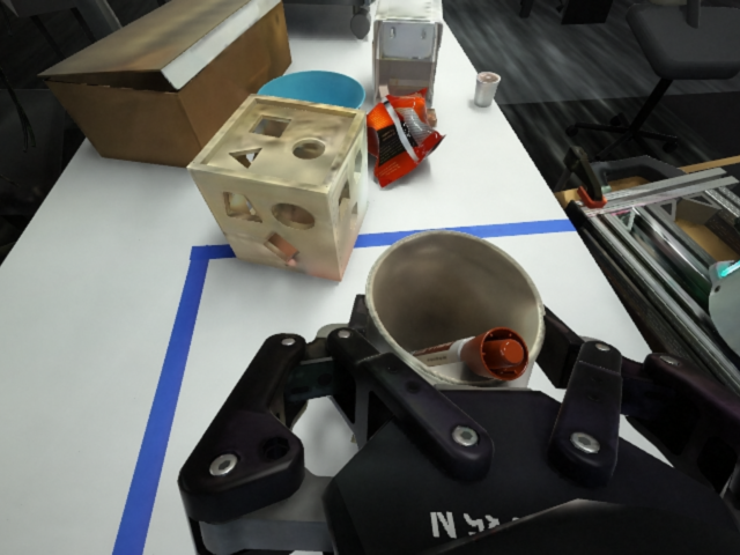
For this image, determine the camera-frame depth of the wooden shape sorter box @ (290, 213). 18.6 inches from the camera.
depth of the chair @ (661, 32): The camera is 52.8 inches from the chair @ (661, 32).
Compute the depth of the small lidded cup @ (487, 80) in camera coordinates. Around 24.0 inches.
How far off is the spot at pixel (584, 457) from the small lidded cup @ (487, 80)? My estimate is 27.5 inches.
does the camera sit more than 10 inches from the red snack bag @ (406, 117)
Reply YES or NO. YES
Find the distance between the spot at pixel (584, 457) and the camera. 2.6 inches from the camera.
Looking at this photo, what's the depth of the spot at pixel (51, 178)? That's 35.6 inches.
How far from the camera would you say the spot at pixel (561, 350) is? About 5.0 inches.
